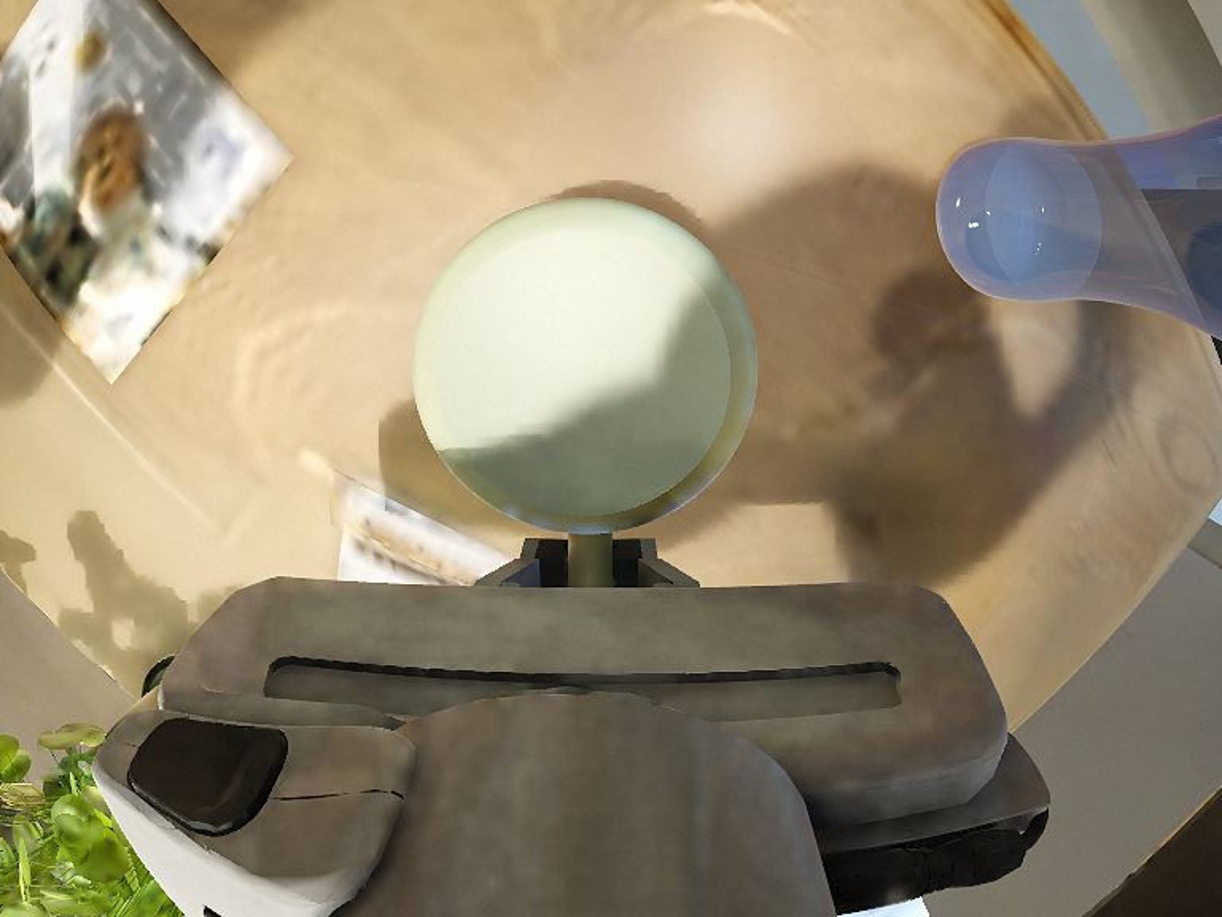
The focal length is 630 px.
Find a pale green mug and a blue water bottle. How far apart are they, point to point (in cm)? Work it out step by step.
Pale green mug: at (578, 429), depth ~ 17.8 cm
Blue water bottle: at (1062, 223), depth ~ 16.1 cm
Difference in the image plane ~ 17.1 cm
Depth difference = 17.8 - 16.1 = 1.7 cm
Distance = sqrt(difference in the image plane**2 + depth difference**2) = sqrt(17.1**2 + 1.7**2) = 17.2 cm
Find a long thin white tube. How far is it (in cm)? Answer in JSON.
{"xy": [438, 542], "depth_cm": 28.0}
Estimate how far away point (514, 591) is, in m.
0.163
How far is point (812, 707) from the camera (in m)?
0.122
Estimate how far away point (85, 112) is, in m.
0.206
